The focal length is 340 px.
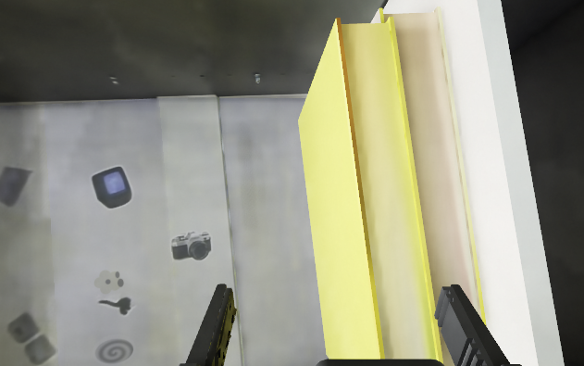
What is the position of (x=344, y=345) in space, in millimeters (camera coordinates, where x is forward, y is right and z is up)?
(257, 42, -128)

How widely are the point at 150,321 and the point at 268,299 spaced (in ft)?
0.47

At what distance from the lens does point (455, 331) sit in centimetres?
11.5

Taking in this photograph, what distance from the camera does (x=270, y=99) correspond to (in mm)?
485

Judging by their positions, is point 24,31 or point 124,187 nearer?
point 24,31

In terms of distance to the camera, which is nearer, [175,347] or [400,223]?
[400,223]

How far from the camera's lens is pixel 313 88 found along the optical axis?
289 millimetres

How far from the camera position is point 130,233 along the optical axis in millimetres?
421

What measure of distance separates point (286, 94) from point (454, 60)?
0.921 ft

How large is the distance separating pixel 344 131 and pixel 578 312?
0.35 m

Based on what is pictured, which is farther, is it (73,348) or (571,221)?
(73,348)

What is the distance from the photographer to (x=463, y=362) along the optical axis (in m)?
0.11

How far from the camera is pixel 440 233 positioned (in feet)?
0.69

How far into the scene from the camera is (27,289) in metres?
0.40

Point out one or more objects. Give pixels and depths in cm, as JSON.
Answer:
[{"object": "yellow book", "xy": [364, 321], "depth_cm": 20.2}]

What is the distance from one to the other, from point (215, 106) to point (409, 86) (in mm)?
299

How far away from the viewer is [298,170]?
1.555 ft

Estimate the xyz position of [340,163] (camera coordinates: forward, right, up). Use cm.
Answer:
(22.7, 3.2, 1.2)
